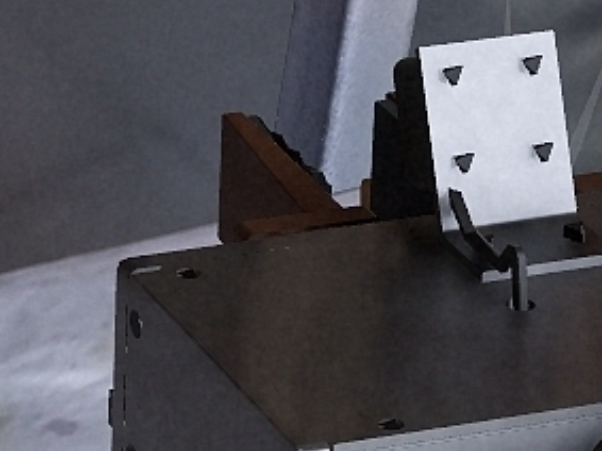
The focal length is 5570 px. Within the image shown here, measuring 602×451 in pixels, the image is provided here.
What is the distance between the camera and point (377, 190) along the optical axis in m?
1.103

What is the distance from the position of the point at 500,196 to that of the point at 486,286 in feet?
0.082

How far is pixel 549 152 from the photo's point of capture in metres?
1.018

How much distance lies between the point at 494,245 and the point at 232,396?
74 millimetres

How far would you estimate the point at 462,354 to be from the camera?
970 millimetres

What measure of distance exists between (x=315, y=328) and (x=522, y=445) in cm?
4.8

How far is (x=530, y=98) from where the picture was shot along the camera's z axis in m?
1.018

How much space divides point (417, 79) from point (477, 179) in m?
0.021

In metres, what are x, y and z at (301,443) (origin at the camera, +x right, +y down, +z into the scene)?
(0.000, 0.037, 0.935)

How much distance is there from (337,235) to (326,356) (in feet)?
0.171

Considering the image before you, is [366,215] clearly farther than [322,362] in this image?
Yes

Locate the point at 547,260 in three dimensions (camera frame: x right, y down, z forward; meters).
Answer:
(0.044, 0.006, 1.003)

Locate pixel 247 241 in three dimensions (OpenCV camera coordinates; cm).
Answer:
(-1.0, 0.3, 101.1)

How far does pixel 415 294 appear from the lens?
39.07 inches

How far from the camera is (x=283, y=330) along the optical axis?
97.6 centimetres

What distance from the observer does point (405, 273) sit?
1001 millimetres

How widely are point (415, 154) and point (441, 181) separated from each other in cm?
1.2

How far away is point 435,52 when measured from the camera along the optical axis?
1011mm

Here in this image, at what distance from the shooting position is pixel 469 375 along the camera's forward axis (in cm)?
96.2
